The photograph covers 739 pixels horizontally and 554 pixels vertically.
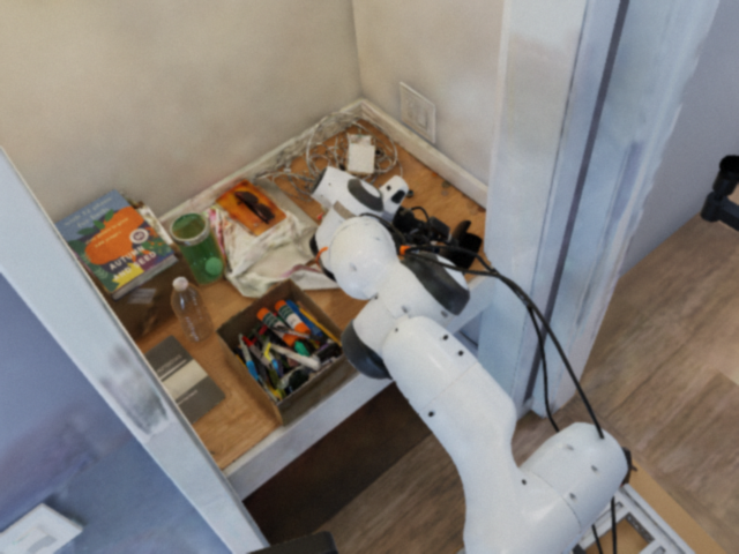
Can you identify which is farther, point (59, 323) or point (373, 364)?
point (373, 364)

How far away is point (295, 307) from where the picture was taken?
1.496 metres

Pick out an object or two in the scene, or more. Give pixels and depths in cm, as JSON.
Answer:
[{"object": "white cloth", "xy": [237, 238], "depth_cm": 166.0}, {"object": "brown storage box", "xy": [237, 326], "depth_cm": 146.0}, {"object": "clear bottle", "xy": [192, 320], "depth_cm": 144.6}, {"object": "colourful publication", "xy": [135, 246], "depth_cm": 143.0}, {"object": "tangled cables", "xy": [311, 171], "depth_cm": 172.8}]

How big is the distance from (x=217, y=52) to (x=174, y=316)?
0.598m

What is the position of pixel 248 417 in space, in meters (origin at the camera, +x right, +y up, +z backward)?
(-0.248, -0.288, -1.410)

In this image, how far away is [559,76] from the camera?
1079 mm

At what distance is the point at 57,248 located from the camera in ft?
1.988

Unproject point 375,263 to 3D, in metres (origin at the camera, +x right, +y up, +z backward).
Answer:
(0.010, 0.020, -1.031)

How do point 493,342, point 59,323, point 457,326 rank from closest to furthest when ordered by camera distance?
1. point 59,323
2. point 457,326
3. point 493,342

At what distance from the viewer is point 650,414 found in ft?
6.965

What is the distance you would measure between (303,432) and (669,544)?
0.719 meters

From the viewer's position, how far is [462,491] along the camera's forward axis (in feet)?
6.648

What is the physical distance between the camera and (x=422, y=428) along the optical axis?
215.1cm

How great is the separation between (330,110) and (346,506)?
1.139 metres

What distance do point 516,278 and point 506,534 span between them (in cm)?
79.1

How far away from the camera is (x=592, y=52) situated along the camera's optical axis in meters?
1.032

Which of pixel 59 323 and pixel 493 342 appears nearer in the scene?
pixel 59 323

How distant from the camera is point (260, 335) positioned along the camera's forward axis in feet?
4.790
